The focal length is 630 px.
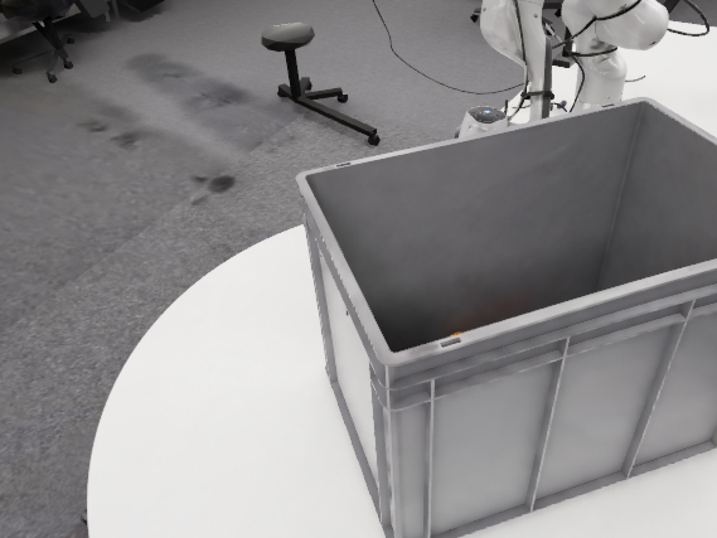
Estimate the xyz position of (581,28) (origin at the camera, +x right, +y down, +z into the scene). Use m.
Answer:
(0.515, -0.556, 1.455)

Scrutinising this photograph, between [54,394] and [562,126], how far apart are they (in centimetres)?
191.2

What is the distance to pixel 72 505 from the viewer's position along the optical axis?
1.832 meters

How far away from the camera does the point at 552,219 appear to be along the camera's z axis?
1.121m

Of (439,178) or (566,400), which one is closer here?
(566,400)

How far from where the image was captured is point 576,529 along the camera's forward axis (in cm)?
92.2

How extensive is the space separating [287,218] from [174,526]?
1987 millimetres

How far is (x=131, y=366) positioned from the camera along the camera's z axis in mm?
1229

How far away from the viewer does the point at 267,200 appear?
2978 mm

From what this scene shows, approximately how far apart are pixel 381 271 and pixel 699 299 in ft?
1.594

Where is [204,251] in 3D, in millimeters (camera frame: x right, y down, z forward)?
(-665, -76, 2716)

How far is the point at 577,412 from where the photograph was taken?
829 millimetres

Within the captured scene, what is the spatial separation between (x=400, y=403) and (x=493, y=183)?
1.576 feet

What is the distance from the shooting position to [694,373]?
86.1 cm

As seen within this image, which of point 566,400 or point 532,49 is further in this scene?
point 532,49

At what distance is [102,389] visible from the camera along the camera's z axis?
2.161 meters

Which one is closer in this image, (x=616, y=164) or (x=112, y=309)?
(x=616, y=164)
